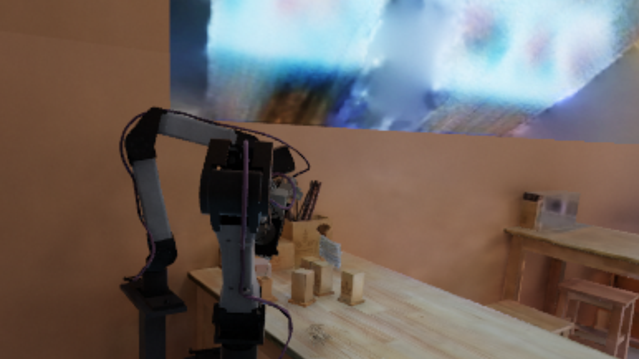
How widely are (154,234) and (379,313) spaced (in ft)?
1.92

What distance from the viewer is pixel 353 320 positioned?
1140 millimetres

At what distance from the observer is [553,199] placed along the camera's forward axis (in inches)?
94.84

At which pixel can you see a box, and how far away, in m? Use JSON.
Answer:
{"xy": [563, 202], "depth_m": 2.473}

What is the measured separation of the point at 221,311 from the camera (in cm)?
76.7

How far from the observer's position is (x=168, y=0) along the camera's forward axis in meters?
1.32

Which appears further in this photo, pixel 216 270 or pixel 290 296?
pixel 216 270

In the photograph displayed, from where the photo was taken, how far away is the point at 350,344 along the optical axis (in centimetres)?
100.5

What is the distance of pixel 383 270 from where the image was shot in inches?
61.65

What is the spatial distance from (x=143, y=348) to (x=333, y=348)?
20.08 inches

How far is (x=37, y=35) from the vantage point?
3.771 ft

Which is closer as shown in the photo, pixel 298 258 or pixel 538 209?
pixel 298 258

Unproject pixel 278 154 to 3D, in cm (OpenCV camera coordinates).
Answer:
(-10.4, -6.0, 123.2)

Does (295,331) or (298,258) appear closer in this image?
(295,331)

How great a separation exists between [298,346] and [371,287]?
456 millimetres

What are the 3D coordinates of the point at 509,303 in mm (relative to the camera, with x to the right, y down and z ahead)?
(878, 579, 2205)

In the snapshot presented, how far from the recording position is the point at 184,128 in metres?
1.13

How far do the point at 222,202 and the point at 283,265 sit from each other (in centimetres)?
89.8
